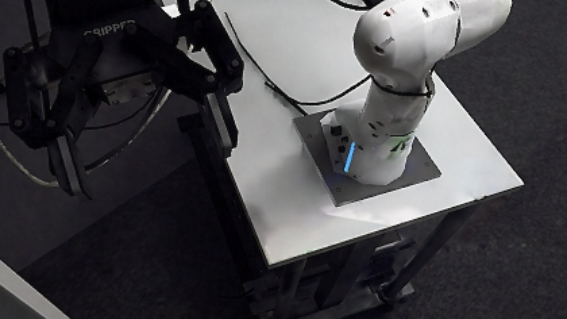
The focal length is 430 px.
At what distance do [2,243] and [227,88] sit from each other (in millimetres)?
1710

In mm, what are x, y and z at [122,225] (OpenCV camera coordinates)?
(-675, 278, 1649)

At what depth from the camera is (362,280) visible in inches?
61.04

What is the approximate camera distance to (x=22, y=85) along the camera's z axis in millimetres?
252

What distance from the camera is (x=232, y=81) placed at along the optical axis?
0.281m

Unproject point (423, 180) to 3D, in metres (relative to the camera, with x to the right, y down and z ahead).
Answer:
(0.287, 0.058, 0.961)

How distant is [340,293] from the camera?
54.18 inches

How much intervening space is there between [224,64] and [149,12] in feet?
0.205

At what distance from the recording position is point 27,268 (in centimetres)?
149.2

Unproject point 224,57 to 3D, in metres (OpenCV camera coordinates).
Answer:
(-0.041, -0.061, 0.280)

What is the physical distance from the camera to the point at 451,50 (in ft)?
2.306

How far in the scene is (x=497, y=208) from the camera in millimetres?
1879

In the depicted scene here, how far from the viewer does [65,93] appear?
0.252 meters

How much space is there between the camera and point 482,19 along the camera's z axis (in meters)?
0.692
